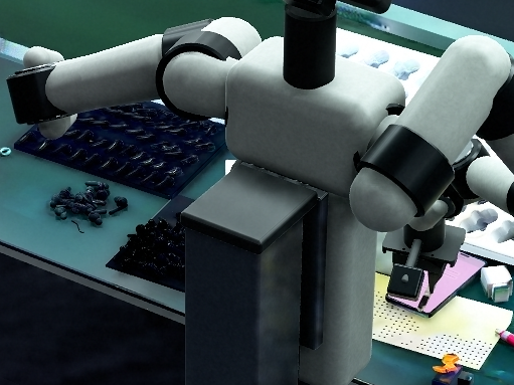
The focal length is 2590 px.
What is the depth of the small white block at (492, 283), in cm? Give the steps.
Actual span ≈ 4.4 cm
Opposite edges: (481, 285), (512, 282)
Span in pixels = √((512 - 481)² + (285 - 282)²) = 31 px
Depth = focal length · actual span / span in pixels = 2590 · 4.4 / 31 = 367.6 cm
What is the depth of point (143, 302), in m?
3.632
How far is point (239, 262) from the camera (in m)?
2.927
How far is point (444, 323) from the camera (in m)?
3.564
